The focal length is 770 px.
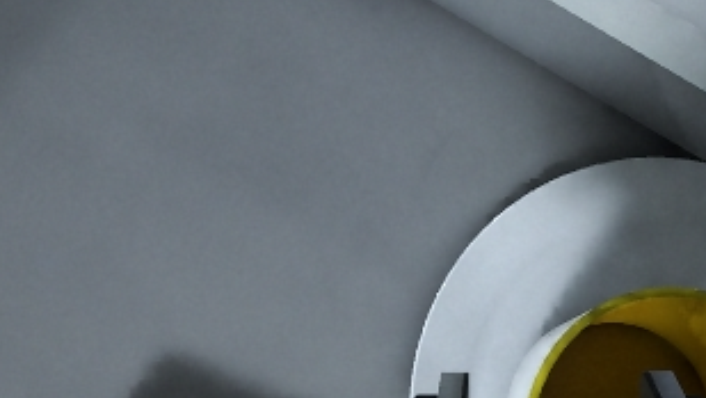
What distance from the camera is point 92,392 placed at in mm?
314

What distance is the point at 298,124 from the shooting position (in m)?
0.326

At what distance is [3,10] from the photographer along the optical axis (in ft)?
1.160

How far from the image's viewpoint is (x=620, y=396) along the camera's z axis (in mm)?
272

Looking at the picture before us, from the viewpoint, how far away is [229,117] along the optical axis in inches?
13.01

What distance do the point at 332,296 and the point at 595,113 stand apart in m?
0.131

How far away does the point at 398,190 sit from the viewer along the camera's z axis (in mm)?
314

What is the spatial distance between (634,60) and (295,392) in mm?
177

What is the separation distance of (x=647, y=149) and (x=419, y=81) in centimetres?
9.9

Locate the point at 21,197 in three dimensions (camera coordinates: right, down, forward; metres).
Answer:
(-0.128, 0.000, 0.334)

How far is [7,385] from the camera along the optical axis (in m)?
0.319

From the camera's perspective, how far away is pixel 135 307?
0.318m

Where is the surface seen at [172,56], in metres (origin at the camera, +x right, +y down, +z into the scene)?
(-0.072, -0.059, 0.340)

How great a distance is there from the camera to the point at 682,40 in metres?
0.206

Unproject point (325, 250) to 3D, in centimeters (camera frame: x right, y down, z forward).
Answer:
(-0.9, 2.0, 31.3)
